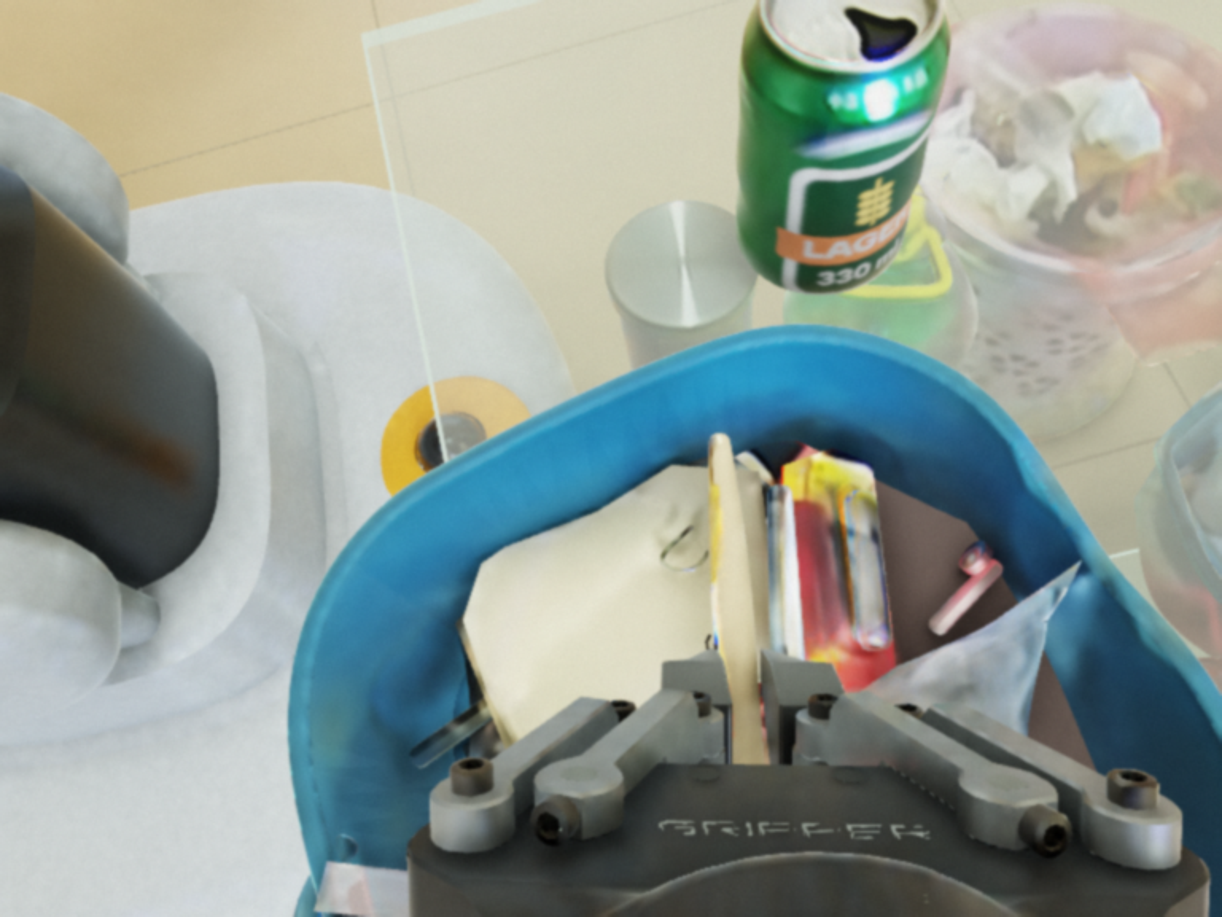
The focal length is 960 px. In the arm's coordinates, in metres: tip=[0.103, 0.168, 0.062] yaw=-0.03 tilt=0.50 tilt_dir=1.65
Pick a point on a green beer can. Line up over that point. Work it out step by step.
Green beer can: at (867, 136)
Going straight down, the gripper lands at: (736, 693)
Gap right in the image: about 0.045 m
Gap up in the image: about 0.163 m
Image right, in the arm's axes = (cos(yaw), sin(yaw)) = (cos(-0.03), sin(-0.03)) = (1.000, -0.030)
Image up, in the arm's axes = (-sin(yaw), cos(yaw)) = (0.030, 1.000)
Move = gap right * image right + gap up * image up = 0.045 * (1.000, -0.030) + 0.163 * (0.030, 1.000) = (0.050, 0.162) m
Target = tip + move = (0.103, 0.168) + (0.050, 0.162) = (0.153, 0.330) m
Length of the move = sqrt(0.050^2 + 0.162^2) = 0.170 m
Lined up to begin with (within 0.02 m)? 0.170 >= 0.02, so no
